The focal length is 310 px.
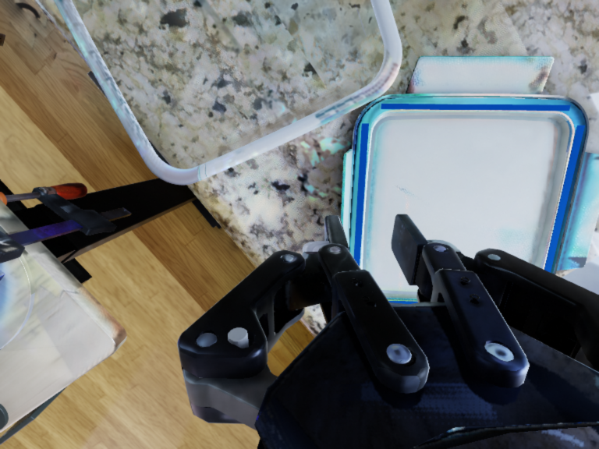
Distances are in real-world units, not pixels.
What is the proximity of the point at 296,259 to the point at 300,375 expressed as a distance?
5.0 cm

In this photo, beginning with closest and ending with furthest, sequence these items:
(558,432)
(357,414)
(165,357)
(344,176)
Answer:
(558,432) → (357,414) → (344,176) → (165,357)

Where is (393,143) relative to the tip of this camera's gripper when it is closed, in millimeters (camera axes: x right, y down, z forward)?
(37, -66, 70)

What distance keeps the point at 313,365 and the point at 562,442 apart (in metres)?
0.049

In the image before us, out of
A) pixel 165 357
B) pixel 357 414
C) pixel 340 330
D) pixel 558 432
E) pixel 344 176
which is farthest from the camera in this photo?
pixel 165 357

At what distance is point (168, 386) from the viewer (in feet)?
4.649

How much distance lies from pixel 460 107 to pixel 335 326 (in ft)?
0.684

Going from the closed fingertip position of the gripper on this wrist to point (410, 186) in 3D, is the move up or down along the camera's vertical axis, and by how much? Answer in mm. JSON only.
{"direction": "up", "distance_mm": 33}

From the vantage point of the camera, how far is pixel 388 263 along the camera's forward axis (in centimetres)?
26.3

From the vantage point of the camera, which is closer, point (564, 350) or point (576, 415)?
point (576, 415)

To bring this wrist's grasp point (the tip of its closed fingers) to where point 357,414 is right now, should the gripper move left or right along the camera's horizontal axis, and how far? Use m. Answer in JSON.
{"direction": "left", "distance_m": 0.024}

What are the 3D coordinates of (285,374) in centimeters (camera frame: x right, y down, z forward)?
(-0.3, 3.6, 7.4)

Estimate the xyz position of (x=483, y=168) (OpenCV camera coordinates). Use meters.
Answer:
(0.145, -0.044, 0.240)

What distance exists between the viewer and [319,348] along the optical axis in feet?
0.261

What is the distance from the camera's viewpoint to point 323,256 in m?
0.119

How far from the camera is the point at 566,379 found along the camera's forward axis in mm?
72

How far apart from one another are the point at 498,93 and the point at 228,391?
0.262 meters

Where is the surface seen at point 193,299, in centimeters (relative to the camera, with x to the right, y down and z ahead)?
(-44.9, 32.0, 130.1)

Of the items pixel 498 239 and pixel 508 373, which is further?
pixel 498 239

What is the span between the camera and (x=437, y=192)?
9.69 inches

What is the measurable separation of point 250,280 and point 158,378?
5.263ft

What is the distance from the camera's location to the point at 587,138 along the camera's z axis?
228 mm

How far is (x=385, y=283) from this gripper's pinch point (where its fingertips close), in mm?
118

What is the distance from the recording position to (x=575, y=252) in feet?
0.836

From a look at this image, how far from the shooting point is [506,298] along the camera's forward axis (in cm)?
12.3

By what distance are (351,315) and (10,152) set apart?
5.194ft
